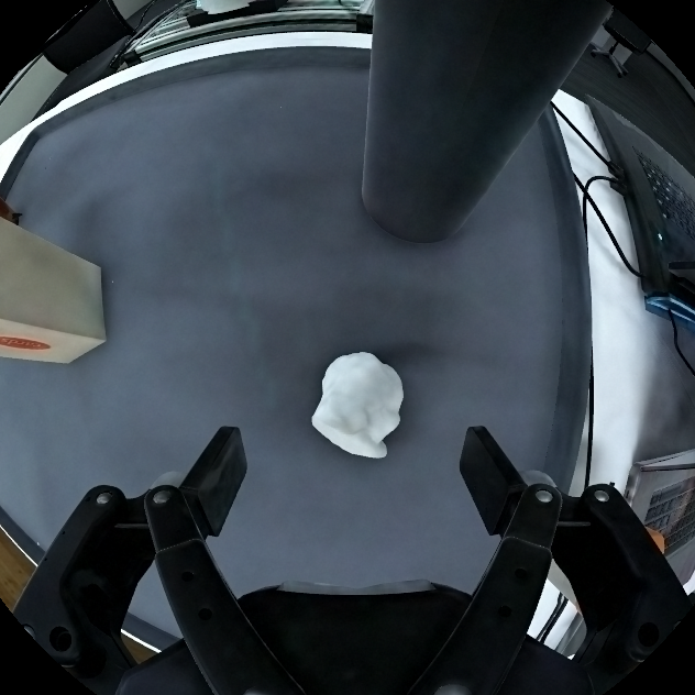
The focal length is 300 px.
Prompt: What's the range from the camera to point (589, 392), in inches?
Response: 6.8 in.

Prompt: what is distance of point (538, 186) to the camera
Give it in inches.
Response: 7.5 in.

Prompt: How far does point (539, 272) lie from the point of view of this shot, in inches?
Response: 7.2 in.

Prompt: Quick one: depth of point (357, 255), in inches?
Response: 7.3 in.

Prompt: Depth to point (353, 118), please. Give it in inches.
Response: 7.8 in.

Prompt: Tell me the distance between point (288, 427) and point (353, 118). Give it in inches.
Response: 9.7 in.

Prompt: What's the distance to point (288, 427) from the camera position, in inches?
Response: 6.9 in.

